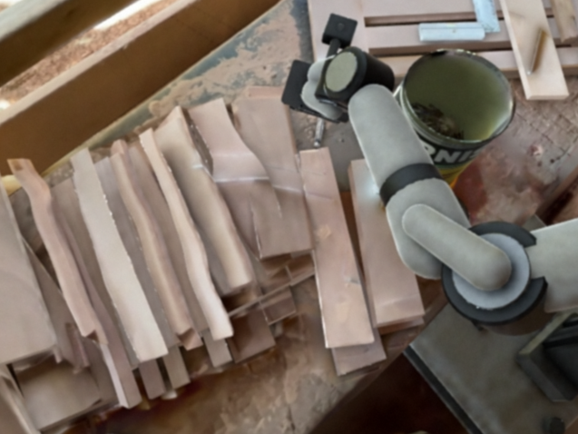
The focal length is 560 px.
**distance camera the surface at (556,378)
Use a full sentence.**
The surface at (556,378) has a depth from the camera of 1.202 m.

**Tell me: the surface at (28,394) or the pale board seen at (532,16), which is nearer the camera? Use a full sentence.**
Comparing the surface at (28,394) and the pale board seen at (532,16), the smaller distance from the camera belongs to the surface at (28,394).

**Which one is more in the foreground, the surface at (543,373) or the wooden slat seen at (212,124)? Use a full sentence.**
Comparing how far the surface at (543,373) and the wooden slat seen at (212,124) are from the camera, the nearer is the wooden slat seen at (212,124).

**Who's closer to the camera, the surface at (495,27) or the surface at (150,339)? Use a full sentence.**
Between the surface at (495,27) and the surface at (150,339), the one closer to the camera is the surface at (150,339).

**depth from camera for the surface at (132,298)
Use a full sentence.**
The estimated depth of the surface at (132,298) from the camera is 0.770 m.

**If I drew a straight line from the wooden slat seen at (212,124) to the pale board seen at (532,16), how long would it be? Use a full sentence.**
The direct distance between the wooden slat seen at (212,124) and the pale board seen at (532,16) works out to 0.603 m.

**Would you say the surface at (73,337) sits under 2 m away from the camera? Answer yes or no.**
yes

